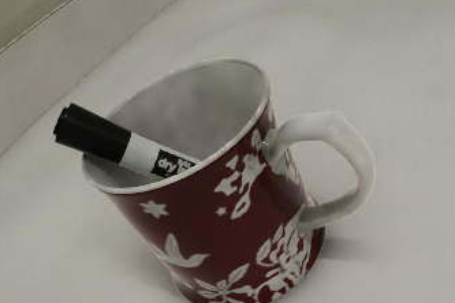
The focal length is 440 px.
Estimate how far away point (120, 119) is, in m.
0.224
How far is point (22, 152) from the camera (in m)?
0.480
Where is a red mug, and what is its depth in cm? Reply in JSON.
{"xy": [237, 204], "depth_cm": 17.0}
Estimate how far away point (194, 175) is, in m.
0.155
